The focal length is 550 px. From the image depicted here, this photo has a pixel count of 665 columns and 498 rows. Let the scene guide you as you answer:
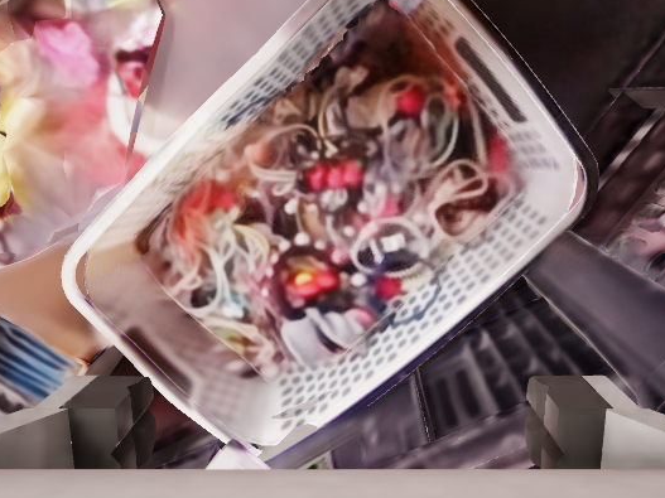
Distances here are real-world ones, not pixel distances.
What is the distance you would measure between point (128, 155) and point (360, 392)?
0.242 m

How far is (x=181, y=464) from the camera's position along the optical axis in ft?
1.348

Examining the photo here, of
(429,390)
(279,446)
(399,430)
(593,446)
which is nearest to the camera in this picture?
(593,446)

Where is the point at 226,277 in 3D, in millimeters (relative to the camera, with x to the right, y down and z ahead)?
(-76, 21, 400)

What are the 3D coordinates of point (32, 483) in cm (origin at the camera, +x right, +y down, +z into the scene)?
(-3.3, 2.6, 6.1)

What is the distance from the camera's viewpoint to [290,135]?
0.378 m

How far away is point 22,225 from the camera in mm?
426

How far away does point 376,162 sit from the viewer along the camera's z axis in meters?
0.365

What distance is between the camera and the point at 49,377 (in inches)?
14.82

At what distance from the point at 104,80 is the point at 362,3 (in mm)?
190

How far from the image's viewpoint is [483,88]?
0.352m

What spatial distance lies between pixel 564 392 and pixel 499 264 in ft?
0.846

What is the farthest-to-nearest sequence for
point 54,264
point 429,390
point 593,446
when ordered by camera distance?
1. point 54,264
2. point 429,390
3. point 593,446

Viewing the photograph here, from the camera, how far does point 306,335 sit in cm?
39.0

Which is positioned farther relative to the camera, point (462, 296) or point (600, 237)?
point (462, 296)

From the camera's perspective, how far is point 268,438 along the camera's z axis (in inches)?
15.02

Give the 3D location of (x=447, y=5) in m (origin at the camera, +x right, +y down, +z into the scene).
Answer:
(0.065, -0.137, 0.308)

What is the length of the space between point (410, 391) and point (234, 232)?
16.2 cm

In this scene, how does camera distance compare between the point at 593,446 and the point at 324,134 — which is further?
the point at 324,134

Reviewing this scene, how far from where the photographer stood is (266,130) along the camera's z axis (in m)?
0.380

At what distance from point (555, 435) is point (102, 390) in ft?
0.275

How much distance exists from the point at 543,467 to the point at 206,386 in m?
0.317

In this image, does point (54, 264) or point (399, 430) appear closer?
point (399, 430)
